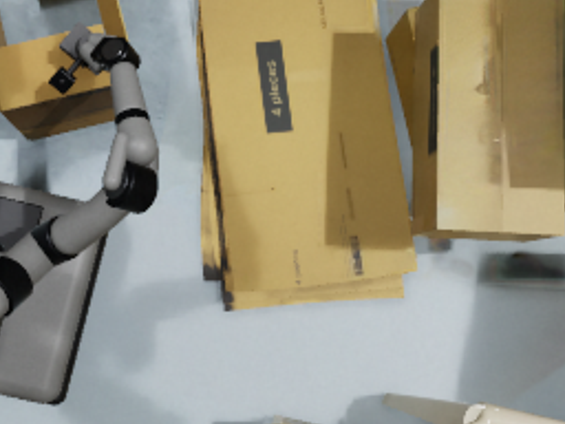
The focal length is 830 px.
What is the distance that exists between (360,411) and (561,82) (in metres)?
0.944

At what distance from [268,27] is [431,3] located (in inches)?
19.68

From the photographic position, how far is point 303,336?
214.8 centimetres

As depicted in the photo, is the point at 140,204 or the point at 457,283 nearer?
the point at 140,204

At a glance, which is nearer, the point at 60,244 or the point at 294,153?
the point at 60,244

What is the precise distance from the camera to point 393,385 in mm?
2158

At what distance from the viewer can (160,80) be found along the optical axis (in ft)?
7.185

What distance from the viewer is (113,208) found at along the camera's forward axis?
1.478m

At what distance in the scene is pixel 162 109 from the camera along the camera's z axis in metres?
2.181

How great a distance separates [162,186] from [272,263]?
13.83 inches

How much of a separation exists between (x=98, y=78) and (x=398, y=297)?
0.940 m

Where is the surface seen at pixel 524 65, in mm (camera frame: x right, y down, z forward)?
(517, -315, 1795)

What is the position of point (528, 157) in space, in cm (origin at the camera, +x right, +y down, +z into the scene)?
(51.8, -11.4, 177.0)

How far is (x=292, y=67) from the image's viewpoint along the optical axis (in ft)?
7.179

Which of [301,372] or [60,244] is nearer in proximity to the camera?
[60,244]

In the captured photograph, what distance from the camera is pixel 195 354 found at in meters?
2.113

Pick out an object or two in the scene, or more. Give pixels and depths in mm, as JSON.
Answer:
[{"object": "brown cardboard box", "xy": [508, 76], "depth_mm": 1787}, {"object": "flat carton", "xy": [398, 277], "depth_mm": 2168}]

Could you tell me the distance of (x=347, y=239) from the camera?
214.8 cm
